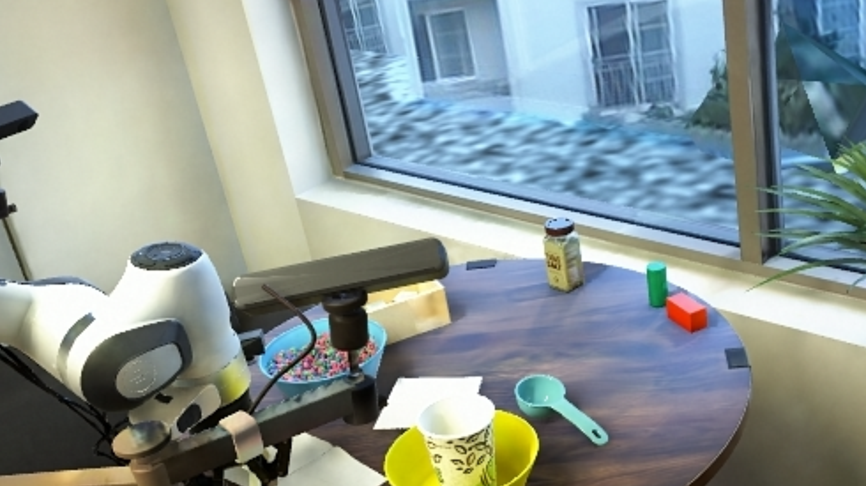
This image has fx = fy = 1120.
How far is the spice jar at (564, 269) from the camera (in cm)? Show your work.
Physical span: about 9.1 cm
Endpoints: (560, 237), (568, 293)
Apparent span = sqrt((568 - 560)^2 + (293 - 237)^2) = 57 px
Depth = focal length * physical span / apparent span = 1120 * 9.1 / 57 = 178.8 cm
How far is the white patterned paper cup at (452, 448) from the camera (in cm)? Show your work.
Physical span: about 7.3 cm
Endpoints: (431, 457), (492, 434)
Apparent span = sqrt((492 - 431)^2 + (457 - 434)^2) = 65 px
Depth = focal length * physical span / apparent span = 1120 * 7.3 / 65 = 125.8 cm
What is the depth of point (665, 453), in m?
1.317
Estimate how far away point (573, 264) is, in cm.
170.5
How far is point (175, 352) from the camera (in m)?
1.097
